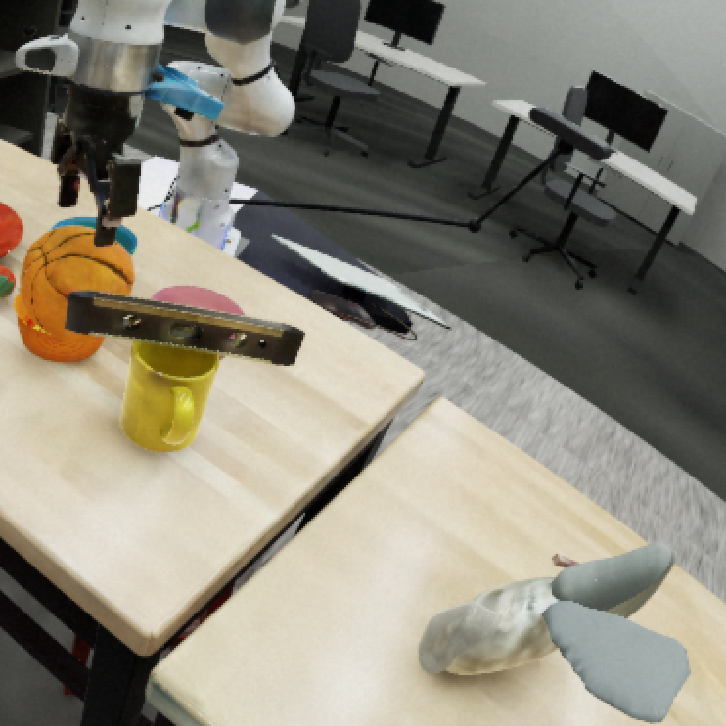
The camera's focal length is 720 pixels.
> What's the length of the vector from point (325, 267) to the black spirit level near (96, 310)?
My estimate is 929 millimeters.
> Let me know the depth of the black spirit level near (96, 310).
The depth is 640 millimeters.
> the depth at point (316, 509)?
Somewhere near 1134 millimeters.
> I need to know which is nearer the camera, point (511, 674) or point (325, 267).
It's point (511, 674).
